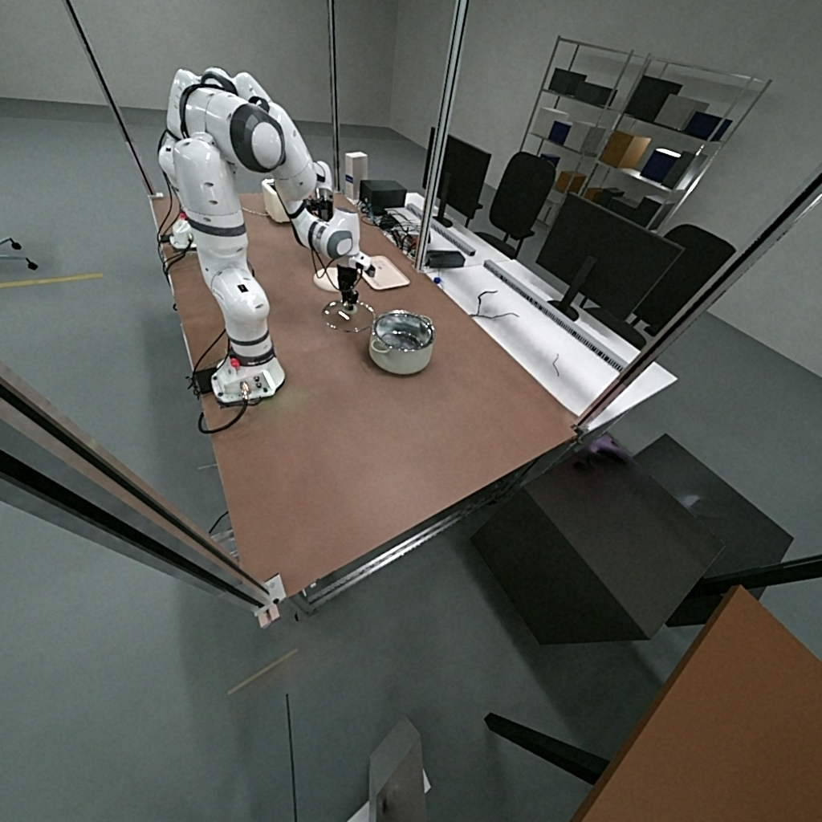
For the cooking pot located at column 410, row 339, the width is 0.24 m.
